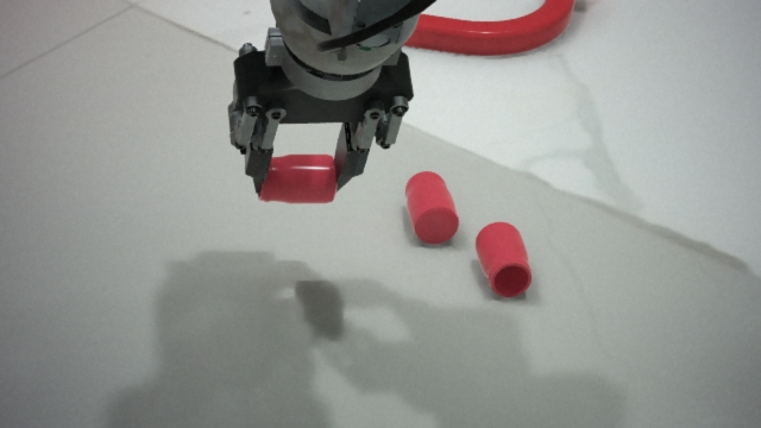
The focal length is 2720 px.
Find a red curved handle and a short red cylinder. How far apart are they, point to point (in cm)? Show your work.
Red curved handle: pixel (438, 33), depth ≈ 177.3 cm
Short red cylinder: pixel (304, 174), depth ≈ 149.9 cm
Gap across the image ≈ 12.4 cm
Depth gap = 177.3 - 149.9 = 27.4 cm
Straight-line distance = √(gap across the image² + depth gap²) = √(12.4² + 27.4²) = 30.1 cm
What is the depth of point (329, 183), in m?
1.502
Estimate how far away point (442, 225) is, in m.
1.580
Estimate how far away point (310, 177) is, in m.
1.500
